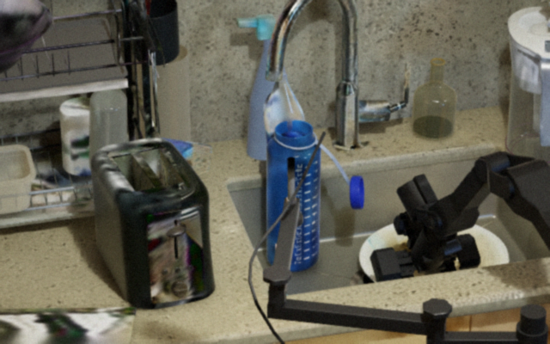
* **camera-to-glass bottle at (427, 125) distance (feet):** 11.2
* **camera-to-black toaster at (152, 230) distance (feet):** 9.5
* **camera-to-wire dish rack at (94, 64) distance (feet):** 10.2
* **camera-to-pixel (106, 255) distance (feet):** 10.1
* **camera-to-pixel (16, 61) distance (feet):** 10.0
* **camera-to-pixel (74, 287) distance (feet):** 9.9
* **depth reading for pixel (296, 200) (feet):** 8.0
* **depth at pixel (242, 294) (feet):** 9.8
